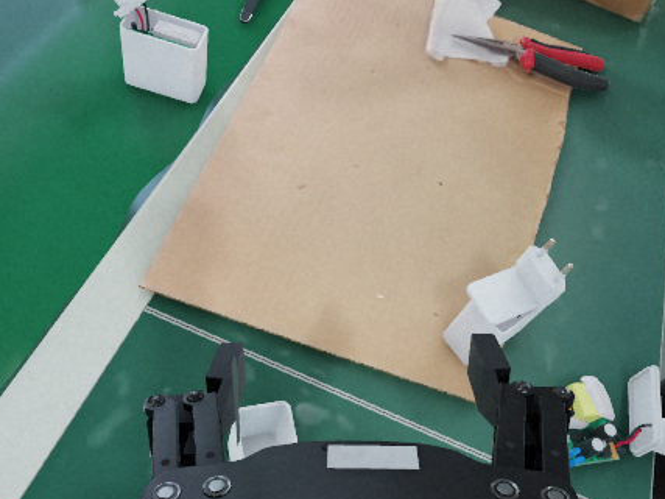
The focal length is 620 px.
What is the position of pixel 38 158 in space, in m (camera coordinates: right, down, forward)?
(-0.211, -0.065, 0.453)

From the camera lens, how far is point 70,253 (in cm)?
42.0

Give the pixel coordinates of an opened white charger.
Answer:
[587,426]

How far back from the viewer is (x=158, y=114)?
496mm

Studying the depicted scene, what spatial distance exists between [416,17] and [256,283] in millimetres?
342

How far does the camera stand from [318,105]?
52.5 cm

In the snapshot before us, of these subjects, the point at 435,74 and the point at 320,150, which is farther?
the point at 435,74

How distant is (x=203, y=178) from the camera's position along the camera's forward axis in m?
0.46

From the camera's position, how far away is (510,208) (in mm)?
508

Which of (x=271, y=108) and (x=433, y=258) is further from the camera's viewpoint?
(x=271, y=108)

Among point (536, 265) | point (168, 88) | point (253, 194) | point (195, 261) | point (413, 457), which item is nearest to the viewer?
point (413, 457)

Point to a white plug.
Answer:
(503, 301)

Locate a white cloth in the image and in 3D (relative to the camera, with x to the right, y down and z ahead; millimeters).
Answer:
(447,16), at (115, -233, 621)

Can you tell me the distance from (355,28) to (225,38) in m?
0.12

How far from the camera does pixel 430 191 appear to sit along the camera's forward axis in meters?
0.50

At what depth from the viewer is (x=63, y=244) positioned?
422mm

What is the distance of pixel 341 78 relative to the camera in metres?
0.55

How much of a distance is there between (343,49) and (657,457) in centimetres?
49.9

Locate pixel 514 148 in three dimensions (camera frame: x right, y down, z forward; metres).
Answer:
(0.161, -0.089, 0.546)

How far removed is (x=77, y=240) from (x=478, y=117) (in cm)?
35.0

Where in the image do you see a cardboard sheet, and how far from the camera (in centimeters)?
[354, 222], 46.9 centimeters
